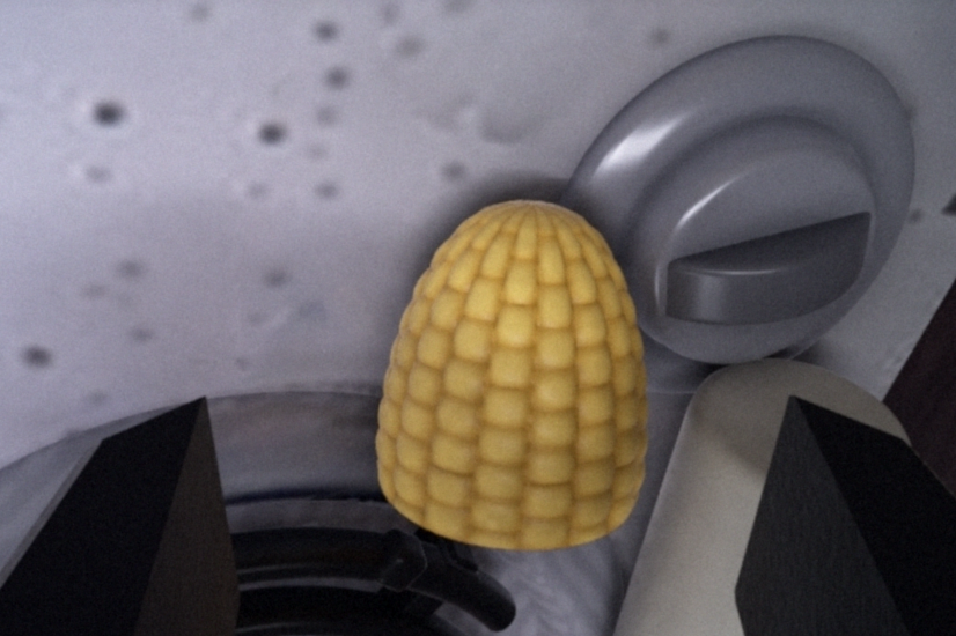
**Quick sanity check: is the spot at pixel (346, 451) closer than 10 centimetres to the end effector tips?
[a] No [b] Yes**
[b]

